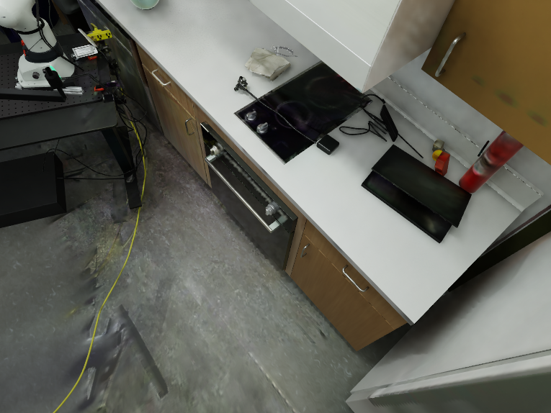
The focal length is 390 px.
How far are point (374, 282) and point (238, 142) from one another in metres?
0.701

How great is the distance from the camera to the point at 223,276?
211.9cm

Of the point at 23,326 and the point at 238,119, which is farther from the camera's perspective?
the point at 23,326

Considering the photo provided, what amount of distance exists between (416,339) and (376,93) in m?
1.054

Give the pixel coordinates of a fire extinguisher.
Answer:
(490, 164)

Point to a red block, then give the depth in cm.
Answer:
(439,165), 139.2 cm

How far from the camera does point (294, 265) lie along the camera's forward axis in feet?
6.115

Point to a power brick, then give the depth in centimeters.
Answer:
(386, 115), 151.6 centimeters

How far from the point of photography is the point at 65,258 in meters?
2.118

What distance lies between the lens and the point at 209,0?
72.53 inches

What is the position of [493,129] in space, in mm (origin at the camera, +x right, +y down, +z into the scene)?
(743, -262, 1321)

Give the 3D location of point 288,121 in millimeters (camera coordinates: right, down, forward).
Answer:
(50, -327, 1493)

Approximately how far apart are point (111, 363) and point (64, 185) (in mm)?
1095

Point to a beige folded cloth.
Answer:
[271,70]

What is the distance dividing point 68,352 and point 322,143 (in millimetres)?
1589

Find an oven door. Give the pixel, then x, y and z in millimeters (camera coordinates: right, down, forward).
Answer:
(266,226), at (-39, 82, 1611)

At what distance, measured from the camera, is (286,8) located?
0.878 meters

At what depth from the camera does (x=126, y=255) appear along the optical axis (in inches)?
84.50

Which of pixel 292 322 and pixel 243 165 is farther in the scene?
pixel 292 322

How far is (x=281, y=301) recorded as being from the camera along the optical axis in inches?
81.57

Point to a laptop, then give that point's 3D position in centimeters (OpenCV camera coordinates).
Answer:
[409, 186], at (45.1, -6.7, 130.3)

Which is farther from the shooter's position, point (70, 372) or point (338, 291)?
point (70, 372)

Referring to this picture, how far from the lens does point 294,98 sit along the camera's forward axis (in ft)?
5.164
